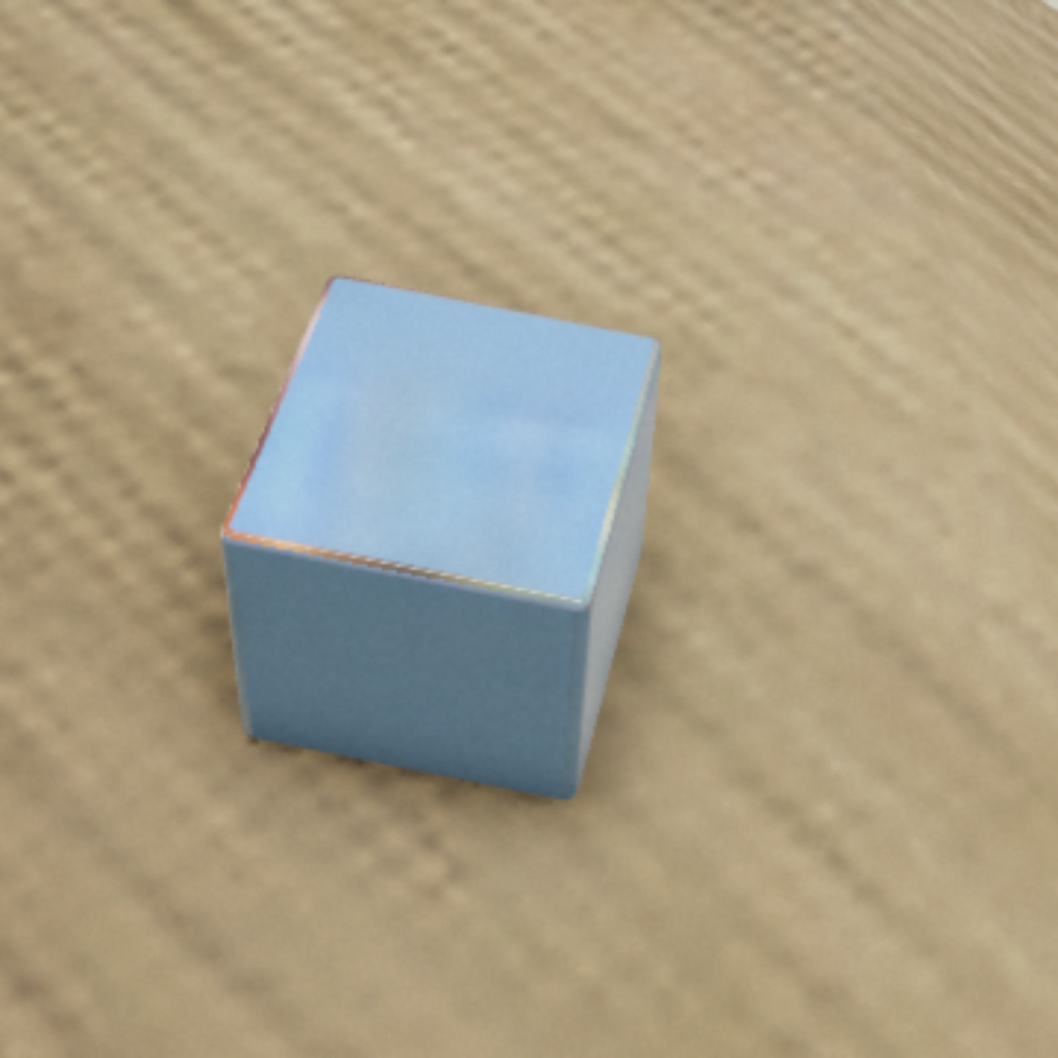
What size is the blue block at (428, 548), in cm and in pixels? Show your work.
Actual size ~ 4.0 cm
Edge pixels: (386, 763), (478, 303)
Apparent size = sqrt((478 - 386)**2 + (763 - 303)**2) = 469 px
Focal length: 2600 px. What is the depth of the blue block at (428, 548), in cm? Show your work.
Depth = focal length * actual size / apparent size = 2600 * 4.0 / 469 = 22.2 cm
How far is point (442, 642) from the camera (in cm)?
20.8
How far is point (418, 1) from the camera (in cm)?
28.5
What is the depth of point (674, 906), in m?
0.22
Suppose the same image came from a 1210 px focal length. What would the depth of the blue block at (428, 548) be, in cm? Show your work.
Depth = focal length * actual size / apparent size = 1210 * 4.0 / 469 = 10.3 cm
